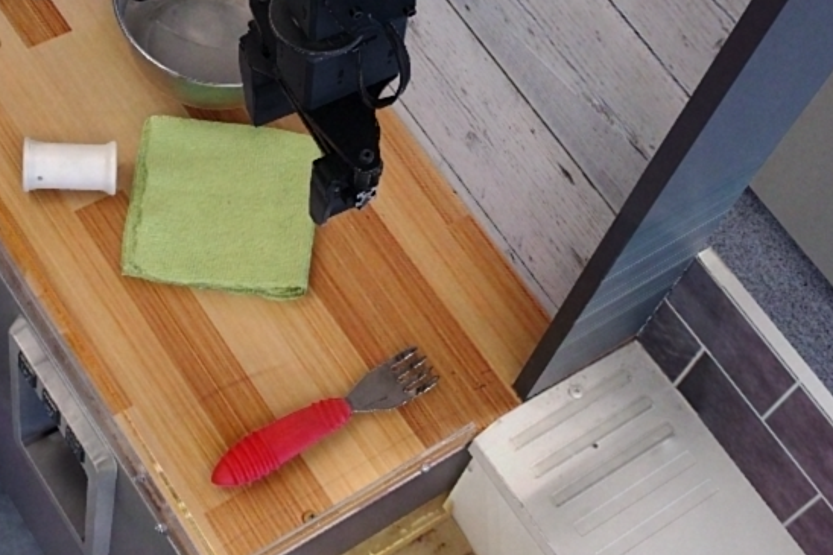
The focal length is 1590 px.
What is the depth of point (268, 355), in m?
0.869
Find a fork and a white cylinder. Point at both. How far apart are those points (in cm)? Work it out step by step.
Fork: pixel (254, 455), depth ≈ 82.6 cm
White cylinder: pixel (50, 166), depth ≈ 87.2 cm
Gap across the image ≈ 19.1 cm
Depth gap = 87.2 − 82.6 = 4.6 cm
Total distance = √(gap across the image² + depth gap²) = √(19.1² + 4.6²) = 19.6 cm
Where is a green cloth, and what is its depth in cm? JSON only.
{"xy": [228, 216], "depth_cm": 89.9}
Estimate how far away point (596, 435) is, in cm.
88.0
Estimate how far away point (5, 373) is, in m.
1.122
